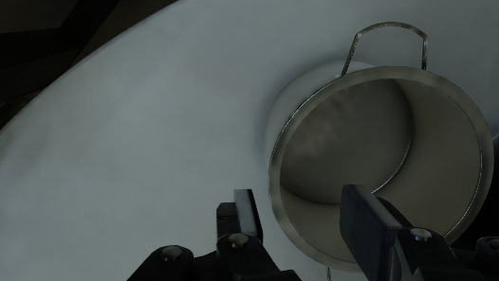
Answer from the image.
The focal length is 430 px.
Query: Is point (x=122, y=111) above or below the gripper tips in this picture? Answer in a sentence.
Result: In the picture, point (x=122, y=111) is above the gripper tips.
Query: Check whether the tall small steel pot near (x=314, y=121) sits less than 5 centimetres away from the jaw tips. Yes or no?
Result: no
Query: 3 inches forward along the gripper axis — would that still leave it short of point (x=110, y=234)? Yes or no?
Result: yes
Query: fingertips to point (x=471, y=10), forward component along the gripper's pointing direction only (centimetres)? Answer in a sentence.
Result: The forward distance from the fingertips along the tool axis to point (x=471, y=10) is 9.7 centimetres.
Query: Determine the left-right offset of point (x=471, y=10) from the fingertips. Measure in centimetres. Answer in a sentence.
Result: Centering the tool tip on point (x=471, y=10) calls for a sideways translation of 11.1 centimetres to the right.
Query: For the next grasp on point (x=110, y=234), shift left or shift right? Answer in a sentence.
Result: Relative to the end effector, point (x=110, y=234) falls on the left.
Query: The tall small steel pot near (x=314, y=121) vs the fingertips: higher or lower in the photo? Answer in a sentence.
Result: The tall small steel pot near (x=314, y=121) is higher in the photo.
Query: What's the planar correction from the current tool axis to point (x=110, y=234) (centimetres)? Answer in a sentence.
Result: The in-plane displacement from the gripper axis to point (x=110, y=234) amounts to 9.6 centimetres to the left and 6.6 centimetres down.
